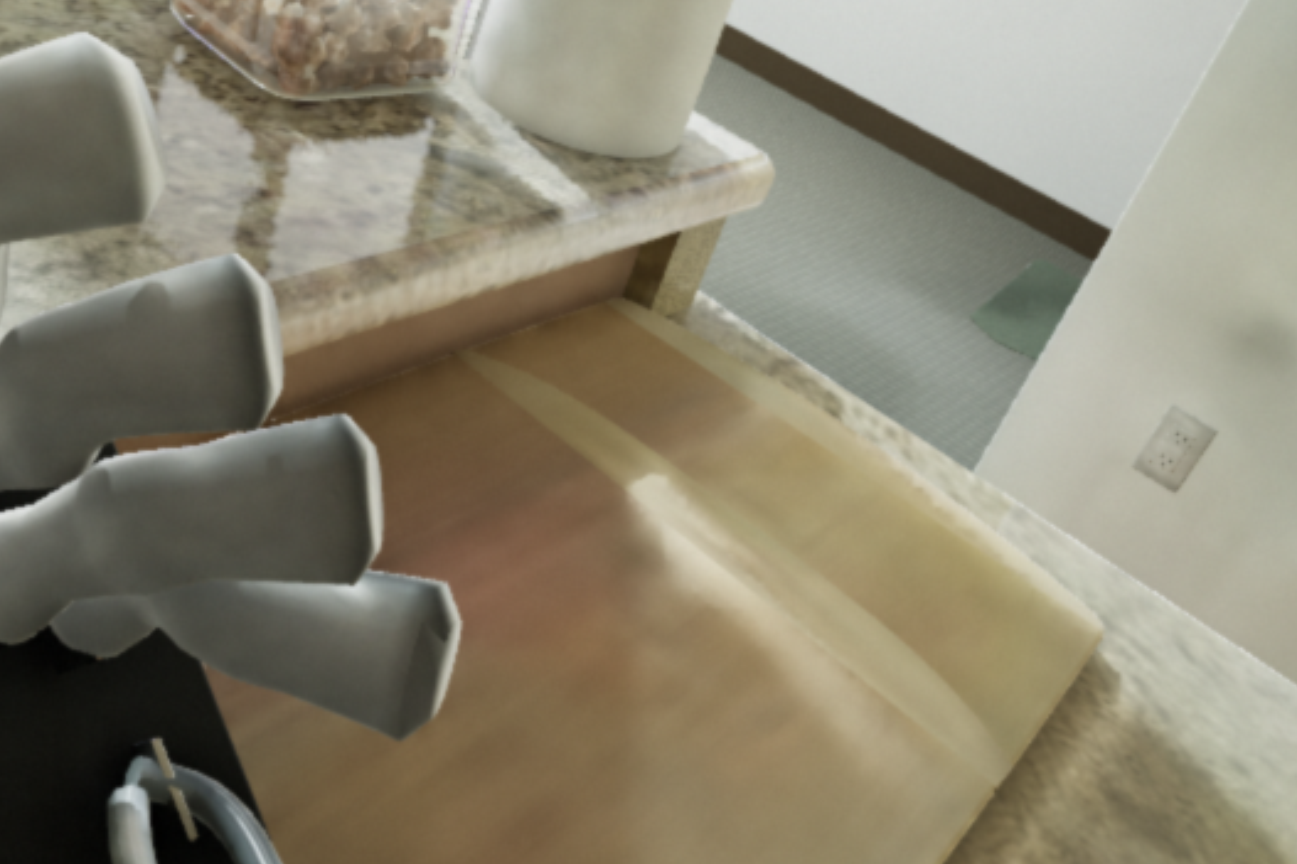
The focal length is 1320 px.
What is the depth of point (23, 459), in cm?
17.9
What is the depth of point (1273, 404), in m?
1.758
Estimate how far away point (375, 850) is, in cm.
42.7
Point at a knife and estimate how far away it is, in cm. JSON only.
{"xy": [180, 500], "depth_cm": 16.9}
